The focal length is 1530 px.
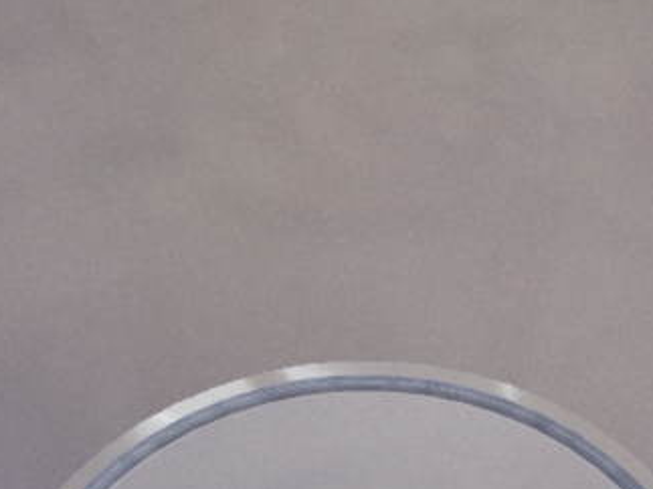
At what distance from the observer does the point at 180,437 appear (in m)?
0.120

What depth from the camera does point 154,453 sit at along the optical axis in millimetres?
119

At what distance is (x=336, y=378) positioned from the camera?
12.3cm

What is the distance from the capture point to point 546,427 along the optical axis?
4.67 inches

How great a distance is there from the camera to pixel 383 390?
12.3cm
